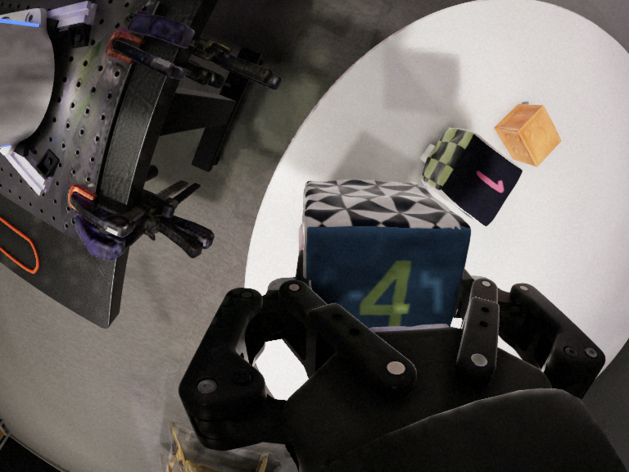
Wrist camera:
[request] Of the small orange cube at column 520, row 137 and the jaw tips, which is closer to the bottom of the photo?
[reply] The jaw tips
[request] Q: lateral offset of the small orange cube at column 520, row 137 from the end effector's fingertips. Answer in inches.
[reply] Right: 7.8 inches
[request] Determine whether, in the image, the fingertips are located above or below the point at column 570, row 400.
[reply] Above
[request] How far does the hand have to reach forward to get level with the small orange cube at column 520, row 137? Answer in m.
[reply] ~0.148 meters
